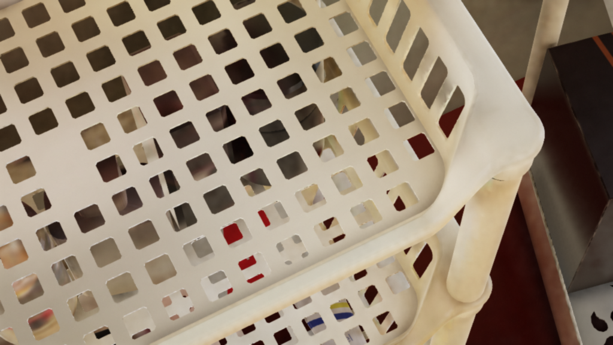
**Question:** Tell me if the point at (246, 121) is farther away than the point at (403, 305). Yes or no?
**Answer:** no

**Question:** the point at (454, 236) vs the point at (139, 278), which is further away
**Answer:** Looks like the point at (454, 236).

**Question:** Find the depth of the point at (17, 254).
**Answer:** Roughly 50.3 centimetres from the viewpoint.

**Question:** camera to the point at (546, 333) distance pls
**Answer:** I'd estimate 74.5 centimetres.

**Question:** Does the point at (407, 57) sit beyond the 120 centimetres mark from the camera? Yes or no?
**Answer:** no

